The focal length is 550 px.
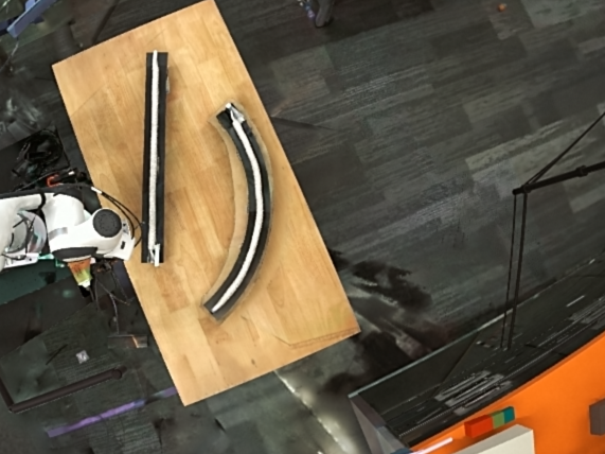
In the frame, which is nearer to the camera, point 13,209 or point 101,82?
point 13,209

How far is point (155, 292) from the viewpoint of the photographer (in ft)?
5.332

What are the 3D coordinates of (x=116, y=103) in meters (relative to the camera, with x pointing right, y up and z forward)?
(-0.597, 0.400, 1.653)

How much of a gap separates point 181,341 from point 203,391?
0.575 feet

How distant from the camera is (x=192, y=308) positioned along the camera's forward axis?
1.636 m

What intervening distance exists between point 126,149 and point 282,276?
0.634 meters

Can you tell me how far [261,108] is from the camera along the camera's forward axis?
1.708 metres

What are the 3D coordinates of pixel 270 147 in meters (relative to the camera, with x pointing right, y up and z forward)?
(-0.099, 0.248, 1.702)

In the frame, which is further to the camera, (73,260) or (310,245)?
(310,245)

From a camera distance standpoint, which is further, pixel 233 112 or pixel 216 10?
pixel 216 10

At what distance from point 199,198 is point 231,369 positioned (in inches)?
21.23

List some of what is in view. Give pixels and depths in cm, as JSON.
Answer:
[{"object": "straight black board", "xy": [160, 191], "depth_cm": 159.1}, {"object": "curved board", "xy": [233, 142], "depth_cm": 163.2}, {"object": "white rope", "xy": [156, 70], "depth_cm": 160.3}]

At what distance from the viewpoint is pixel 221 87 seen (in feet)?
5.570

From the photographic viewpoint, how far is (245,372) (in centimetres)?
164.0

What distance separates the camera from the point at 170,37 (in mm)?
1690

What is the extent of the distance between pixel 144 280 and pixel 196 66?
709mm

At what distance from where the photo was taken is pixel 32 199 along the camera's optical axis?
3.559 feet

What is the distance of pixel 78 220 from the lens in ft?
3.832
